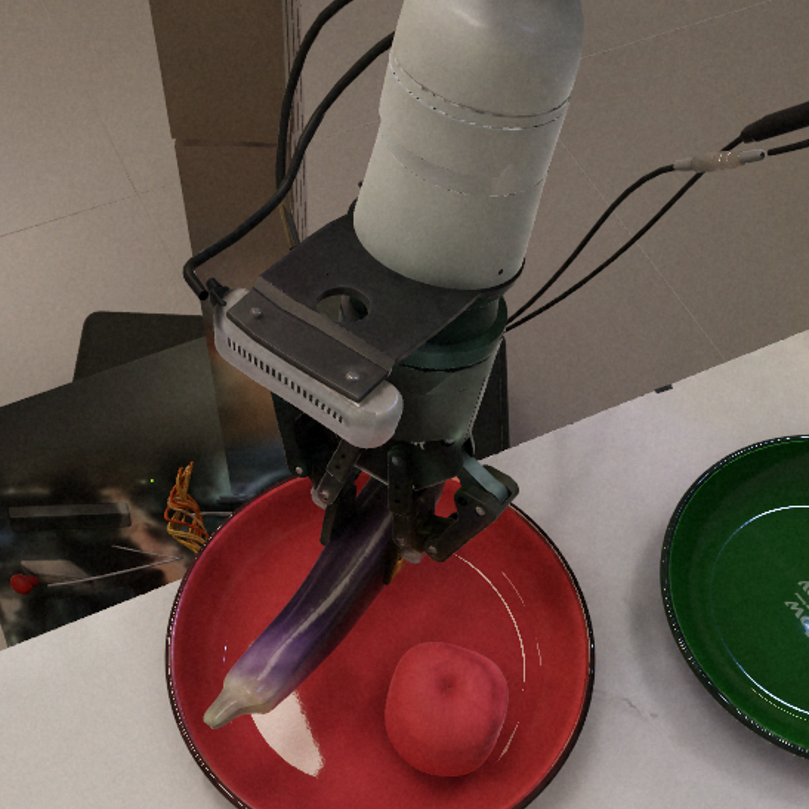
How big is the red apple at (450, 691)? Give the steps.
Actual size ≈ 7.4 cm
Edges: (424, 771), (465, 648)
Apparent size = √((465 - 424)² + (771 - 648)²) = 130 px
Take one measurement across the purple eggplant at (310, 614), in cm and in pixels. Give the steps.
Actual size ≈ 3.6 cm
Edges: (289, 599), (343, 638)
Apparent size = √((343 - 289)² + (638 - 599)²) = 67 px
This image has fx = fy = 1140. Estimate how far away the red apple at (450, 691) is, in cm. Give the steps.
Depth = focal length · actual size / apparent size = 1140 · 7.4 / 130 = 64.9 cm
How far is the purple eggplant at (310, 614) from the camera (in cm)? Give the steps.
Depth = focal length · actual size / apparent size = 1140 · 3.6 / 67 = 61.3 cm
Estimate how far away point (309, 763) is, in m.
0.650
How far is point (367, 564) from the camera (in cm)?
61.3
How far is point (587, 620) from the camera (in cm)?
66.3
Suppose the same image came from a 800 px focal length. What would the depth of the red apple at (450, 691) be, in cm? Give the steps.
Depth = focal length · actual size / apparent size = 800 · 7.4 / 130 = 45.5 cm
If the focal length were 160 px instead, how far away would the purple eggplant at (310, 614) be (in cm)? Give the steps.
Depth = focal length · actual size / apparent size = 160 · 3.6 / 67 = 8.6 cm
